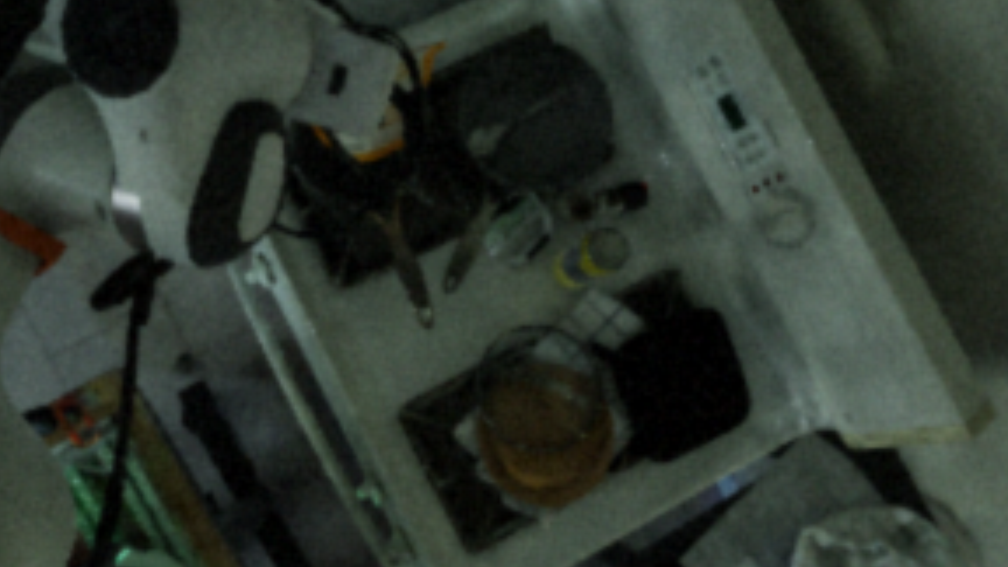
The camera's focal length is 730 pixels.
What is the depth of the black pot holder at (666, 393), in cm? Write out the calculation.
Actual size ~ 17.4 cm
Opposite edges: (655, 326), (699, 447)
Size in pixels = sqrt((699 - 655)**2 + (447 - 326)**2) = 129 px
Distance = focal length * actual size / size in pixels = 730 * 17.4 / 129 = 98.5 cm
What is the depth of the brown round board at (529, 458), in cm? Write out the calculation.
Actual size ~ 17.5 cm
Opposite edges: (483, 465), (615, 446)
Size in pixels = sqrt((615 - 483)**2 + (465 - 446)**2) = 133 px
Distance = focal length * actual size / size in pixels = 730 * 17.5 / 133 = 96.1 cm
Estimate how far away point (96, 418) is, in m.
1.09
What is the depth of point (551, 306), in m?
1.01
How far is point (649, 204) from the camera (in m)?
1.04
